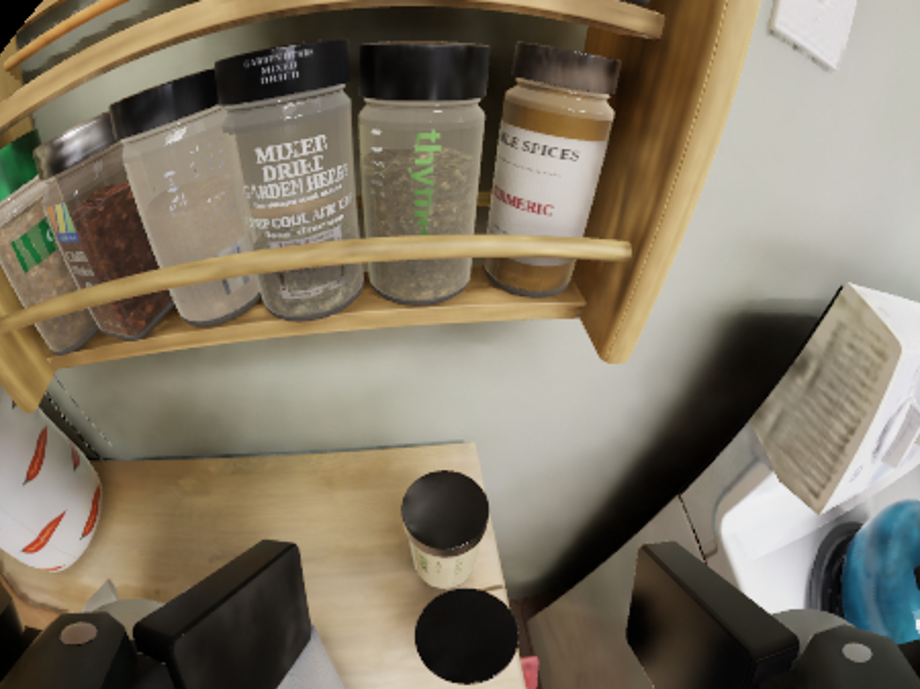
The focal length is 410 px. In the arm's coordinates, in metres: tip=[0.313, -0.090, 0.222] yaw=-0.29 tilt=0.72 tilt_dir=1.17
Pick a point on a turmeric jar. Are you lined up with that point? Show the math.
Turmeric jar: pixel (557, 197)
Where the gripper would land if lowered vertically: (452, 644)
Gap right in the image ≈ 0.028 m
Gap up in the image ≈ 0.127 m
Image right, in the arm's axes = (cos(yaw), sin(yaw)) = (cos(-0.29), sin(-0.29)) = (0.958, -0.286)
Image up, in the arm's axes = (-sin(yaw), cos(yaw)) = (0.286, 0.958)
Move = gap right × image right + gap up × image up = 0.028 × (0.958, -0.286) + 0.127 × (0.286, 0.958) = (0.063, 0.114) m
New position = tip + move = (0.313, -0.090) + (0.063, 0.114) = (0.376, 0.024) m
Length of the move = √(0.063² + 0.114²) = 0.130 m
Lined up (within 0.02 m)? 0.130 ≥ 0.02, so no
